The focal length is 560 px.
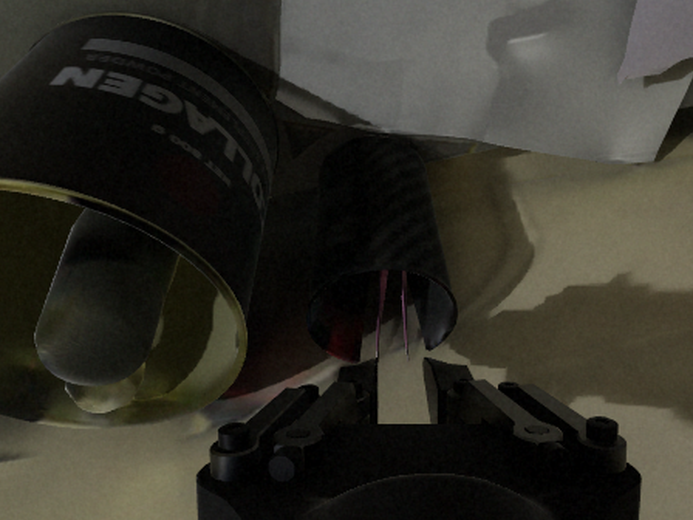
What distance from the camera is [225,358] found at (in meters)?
0.247

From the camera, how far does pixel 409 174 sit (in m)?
0.288

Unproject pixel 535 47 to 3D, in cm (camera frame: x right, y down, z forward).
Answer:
(9.4, -10.6, 27.3)

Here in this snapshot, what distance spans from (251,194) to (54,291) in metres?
0.086

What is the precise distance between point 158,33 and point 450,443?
0.729ft

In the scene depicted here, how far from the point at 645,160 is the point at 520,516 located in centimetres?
29.2

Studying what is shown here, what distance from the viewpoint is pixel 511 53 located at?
27.5cm

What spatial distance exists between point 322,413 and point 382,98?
202mm

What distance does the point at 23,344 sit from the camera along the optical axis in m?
0.267

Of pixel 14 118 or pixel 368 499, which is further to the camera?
pixel 14 118

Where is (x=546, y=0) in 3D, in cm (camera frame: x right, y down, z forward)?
(9.5, -12.2, 25.8)

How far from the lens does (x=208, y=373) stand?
253 mm

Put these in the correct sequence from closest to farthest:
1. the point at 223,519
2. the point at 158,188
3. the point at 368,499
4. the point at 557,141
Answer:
the point at 368,499 < the point at 223,519 < the point at 158,188 < the point at 557,141

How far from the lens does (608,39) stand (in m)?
0.269

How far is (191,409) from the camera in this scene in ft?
0.806

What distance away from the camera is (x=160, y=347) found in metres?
0.283

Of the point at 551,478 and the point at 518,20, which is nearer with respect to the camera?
the point at 551,478

